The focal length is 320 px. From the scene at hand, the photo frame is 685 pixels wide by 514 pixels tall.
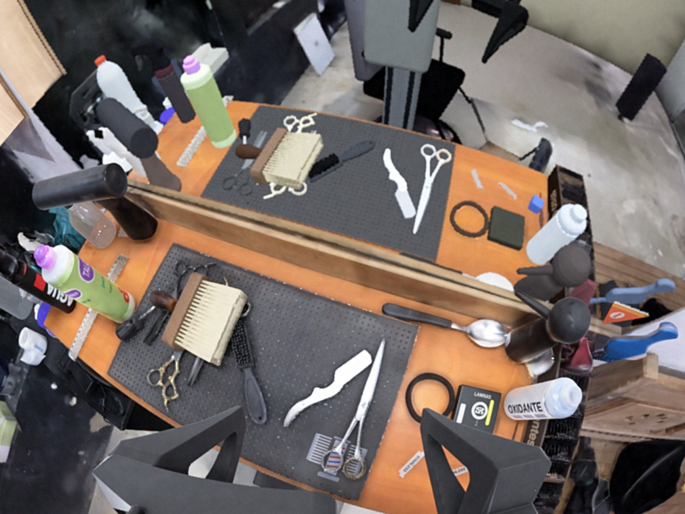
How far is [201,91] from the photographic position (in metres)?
0.226

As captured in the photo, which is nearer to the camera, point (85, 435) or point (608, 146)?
point (608, 146)

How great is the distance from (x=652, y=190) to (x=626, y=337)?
23.5 cm

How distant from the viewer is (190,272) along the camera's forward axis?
0.465m

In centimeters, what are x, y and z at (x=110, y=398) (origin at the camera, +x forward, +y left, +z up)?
(52.8, 51.3, -31.3)

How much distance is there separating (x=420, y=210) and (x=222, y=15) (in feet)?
0.743

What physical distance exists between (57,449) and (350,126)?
1.630 metres

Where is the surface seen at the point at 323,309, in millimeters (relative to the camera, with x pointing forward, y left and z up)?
(433, 27, -72)

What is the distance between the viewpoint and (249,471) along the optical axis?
949mm

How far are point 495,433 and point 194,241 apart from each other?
545mm

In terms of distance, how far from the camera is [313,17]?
14.7cm

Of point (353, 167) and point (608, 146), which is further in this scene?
point (353, 167)

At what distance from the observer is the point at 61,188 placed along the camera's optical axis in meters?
0.342

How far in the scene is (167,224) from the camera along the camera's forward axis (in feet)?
1.687

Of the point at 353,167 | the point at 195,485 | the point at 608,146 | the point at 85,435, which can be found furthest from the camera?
the point at 85,435

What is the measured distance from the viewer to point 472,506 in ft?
0.249

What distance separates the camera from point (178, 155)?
331mm
